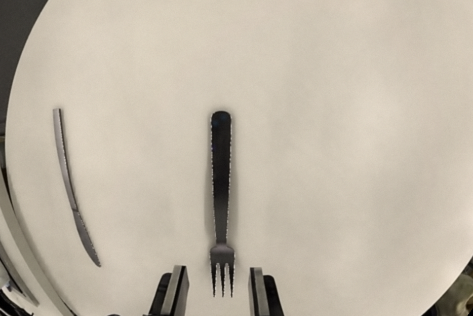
Question: Looking at the gripper, is the knife near (x=90, y=246) off to its left or its right?
Answer: Left.

Question: Operator check: the point at (x=315, y=284) left or right of TCP?
Answer: Right.

Question: The fork near (x=221, y=134) — how far ahead of the fingertips along the approach axis?
Answer: 2.7 inches.

Question: In this image, how far are the gripper's fingertips from the point at (x=157, y=233)?
Answer: 4.0 inches.

Question: Robot self-check: advance 5 inches in gripper direction; still short of the knife near (x=90, y=246)? Write 1 for yes and 0 for no.
Answer: 0

